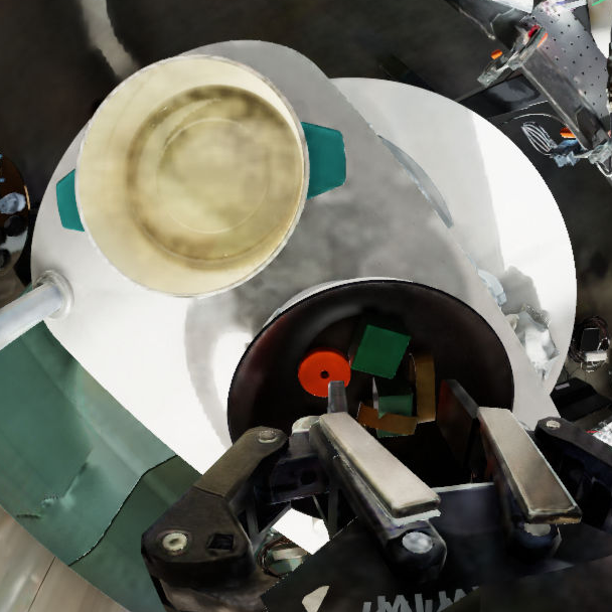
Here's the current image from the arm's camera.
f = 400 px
Looking down the gripper's axis, how far ahead of the tips is the green block at (368, 352) (inches)? -> The approach-axis offset between the TCP and the green block at (368, 352) is 3.3 inches.
Looking down the gripper's axis, how far ahead of the tips is the long brown band at (425, 399) (inches)? -> The approach-axis offset between the TCP and the long brown band at (425, 399) is 3.5 inches.
Looking down the gripper's axis, how far ahead of the tips is the cream pot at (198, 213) (inches)? -> The approach-axis offset between the TCP and the cream pot is 3.8 inches.
Looking down the gripper's axis, how far ahead of the tips is the brown band at (410, 423) (inches)? -> The approach-axis offset between the TCP and the brown band at (410, 423) is 3.1 inches.
Looking down the gripper's axis, how far ahead of the tips is the spot at pixel (378, 372) (inches)? -> The approach-axis offset between the TCP and the spot at pixel (378, 372) is 3.3 inches.
Looking down the gripper's axis, how far ahead of the tips is the spot at pixel (297, 270) (inches)? -> The approach-axis offset between the TCP and the spot at pixel (297, 270) is 5.1 inches.
How far away does the spot at pixel (404, 216) sit from the point where this was shot (inches)? -> The spot at pixel (404, 216) is at a depth of 10.5 inches.
